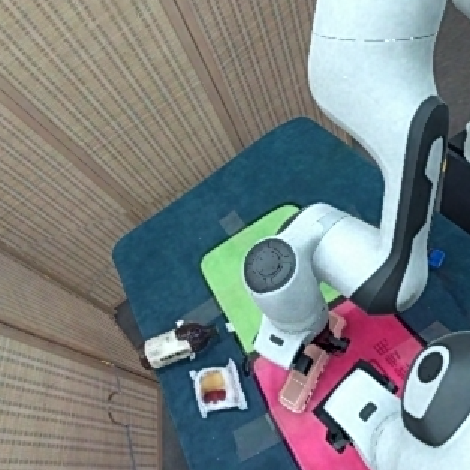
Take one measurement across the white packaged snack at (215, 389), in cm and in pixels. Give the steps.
Actual size ≈ 9.4 cm
Endpoints: (196, 395), (239, 382)
Size in pixels = √((239 − 196)² + (395 − 382)²) = 45 px
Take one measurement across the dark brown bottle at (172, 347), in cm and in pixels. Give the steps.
Actual size ≈ 17.2 cm
Endpoints: (142, 366), (207, 326)
Size in pixels = √((207 − 142)² + (366 − 326)²) = 76 px
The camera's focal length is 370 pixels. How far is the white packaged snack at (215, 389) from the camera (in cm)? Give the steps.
Depth = focal length × actual size ÷ size in pixels = 370 × 9.4 ÷ 45 = 77.3 cm
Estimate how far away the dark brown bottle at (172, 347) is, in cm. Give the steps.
Depth = focal length × actual size ÷ size in pixels = 370 × 17.2 ÷ 76 = 83.7 cm
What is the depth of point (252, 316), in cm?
81.4
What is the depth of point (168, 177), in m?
1.50
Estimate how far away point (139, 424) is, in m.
1.41
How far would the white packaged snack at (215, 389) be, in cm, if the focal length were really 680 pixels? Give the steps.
Depth = focal length × actual size ÷ size in pixels = 680 × 9.4 ÷ 45 = 142.0 cm
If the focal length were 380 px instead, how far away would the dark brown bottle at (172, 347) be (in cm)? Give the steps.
Depth = focal length × actual size ÷ size in pixels = 380 × 17.2 ÷ 76 = 86.0 cm
